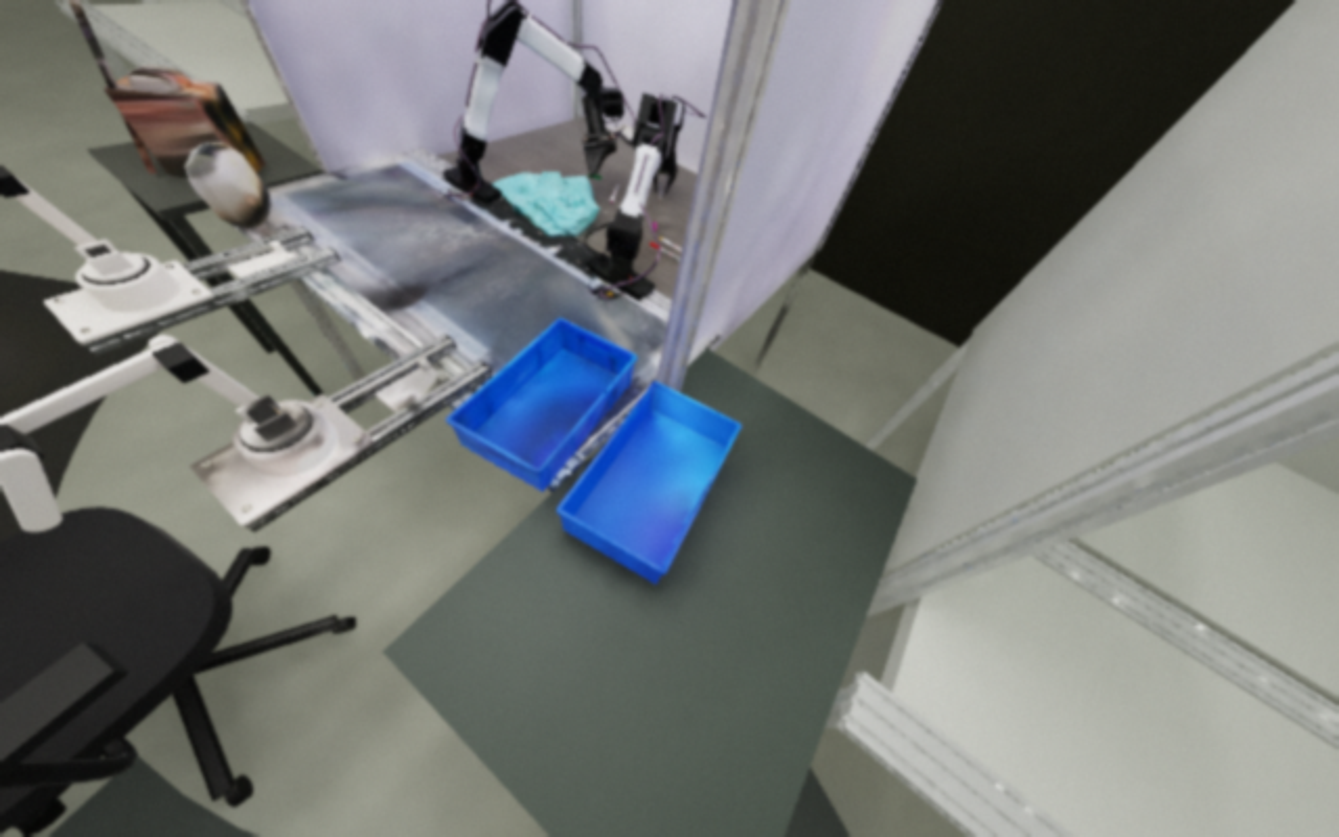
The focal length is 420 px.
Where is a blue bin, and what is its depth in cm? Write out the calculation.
Position in the image: (555, 411)
Edges: (490, 462), (593, 333)
Size in pixels = √((593 − 490)² + (462 − 333)²) = 165 px
True size ≈ 33.9 cm
Distance from the camera = focal length × true size / size in pixels = 420 × 33.9 / 165 = 86.3 cm
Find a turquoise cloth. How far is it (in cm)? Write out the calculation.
Position in the image: (545, 193)
Edges: (510, 204), (596, 204)
Size in pixels = 596 − 510 = 86 px
True size ≈ 25.8 cm
Distance from the camera = focal length × true size / size in pixels = 420 × 25.8 / 86 = 126.0 cm
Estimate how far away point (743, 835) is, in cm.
52.8
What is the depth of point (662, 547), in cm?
72.8
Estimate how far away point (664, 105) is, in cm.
106.7
